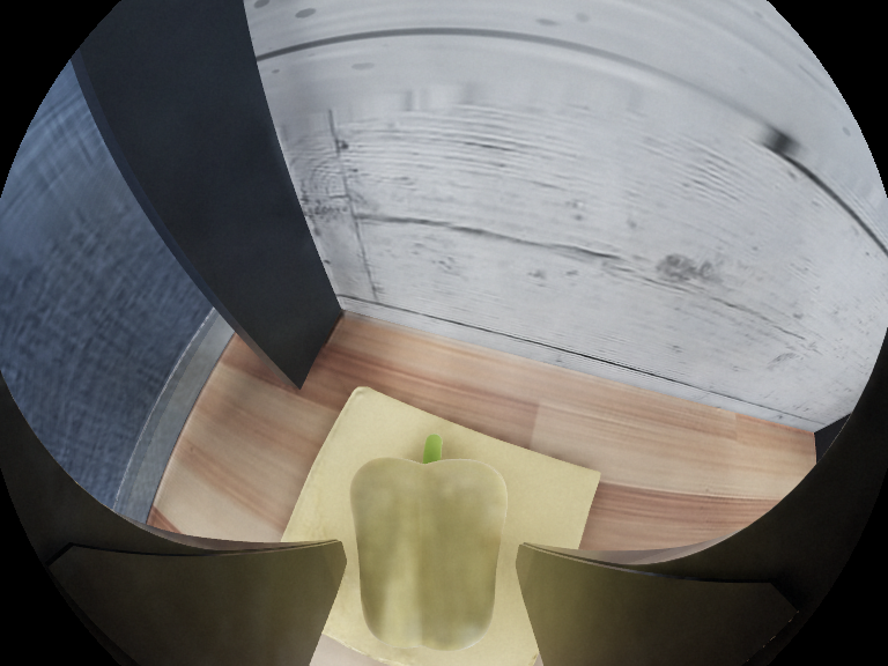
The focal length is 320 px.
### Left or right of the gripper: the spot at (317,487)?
Left!

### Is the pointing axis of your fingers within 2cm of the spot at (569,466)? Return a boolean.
false

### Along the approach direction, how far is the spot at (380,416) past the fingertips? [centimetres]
Approximately 4.3cm.

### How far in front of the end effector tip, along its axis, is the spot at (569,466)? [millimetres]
Roughly 28mm.

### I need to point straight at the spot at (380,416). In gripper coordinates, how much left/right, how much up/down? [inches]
Shift 0.8in to the left and 1.2in up.

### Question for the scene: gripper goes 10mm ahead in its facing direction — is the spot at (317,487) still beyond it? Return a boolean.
true

